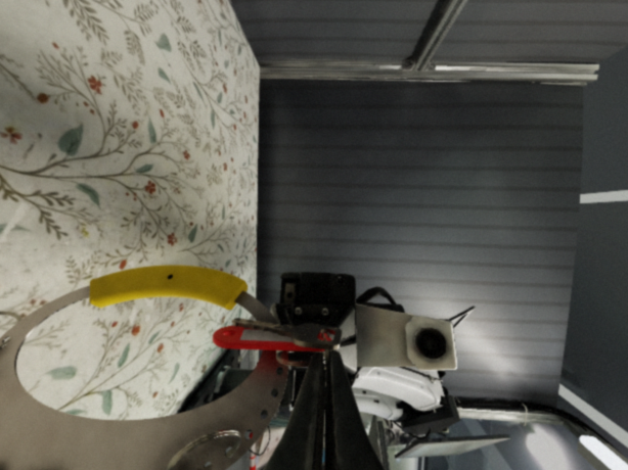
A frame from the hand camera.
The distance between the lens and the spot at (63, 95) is 7.7 in.
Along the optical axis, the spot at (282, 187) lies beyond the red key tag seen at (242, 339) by 25.3 in.
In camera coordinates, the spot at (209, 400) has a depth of 16.6 in.
